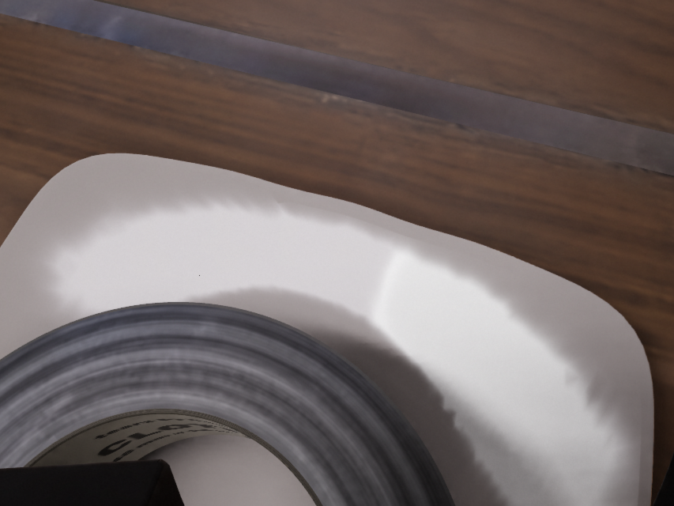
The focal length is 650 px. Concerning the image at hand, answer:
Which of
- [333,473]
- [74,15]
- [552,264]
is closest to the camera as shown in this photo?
[333,473]

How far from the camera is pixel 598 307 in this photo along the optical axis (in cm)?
19.1

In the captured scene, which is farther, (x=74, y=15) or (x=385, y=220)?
(x=74, y=15)

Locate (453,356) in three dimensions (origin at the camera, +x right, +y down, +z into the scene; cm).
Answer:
(3.6, 3.2, 20.1)

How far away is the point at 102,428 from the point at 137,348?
2.0 centimetres

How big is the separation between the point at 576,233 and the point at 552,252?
0.038 ft

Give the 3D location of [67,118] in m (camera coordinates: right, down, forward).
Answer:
(-0.108, -0.053, 0.261)

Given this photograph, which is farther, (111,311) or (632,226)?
(632,226)

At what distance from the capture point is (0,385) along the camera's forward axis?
0.151 m

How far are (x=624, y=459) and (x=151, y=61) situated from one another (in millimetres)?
225

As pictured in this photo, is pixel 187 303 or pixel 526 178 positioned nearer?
pixel 187 303

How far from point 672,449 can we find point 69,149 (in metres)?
0.238

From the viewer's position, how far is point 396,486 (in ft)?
0.450

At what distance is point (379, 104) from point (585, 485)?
0.152 m

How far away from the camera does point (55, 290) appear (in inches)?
8.33

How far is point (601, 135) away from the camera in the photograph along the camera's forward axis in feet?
0.804

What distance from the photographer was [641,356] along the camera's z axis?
7.26 inches

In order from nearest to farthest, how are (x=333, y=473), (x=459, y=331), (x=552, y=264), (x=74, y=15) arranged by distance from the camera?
1. (x=333, y=473)
2. (x=459, y=331)
3. (x=552, y=264)
4. (x=74, y=15)

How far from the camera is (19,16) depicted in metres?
0.282

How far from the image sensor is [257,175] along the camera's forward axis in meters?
0.246

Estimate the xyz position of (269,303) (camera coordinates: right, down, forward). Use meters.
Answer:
(-0.022, 0.017, 0.214)

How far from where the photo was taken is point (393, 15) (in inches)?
10.69

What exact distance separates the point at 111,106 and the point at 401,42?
12.0 cm
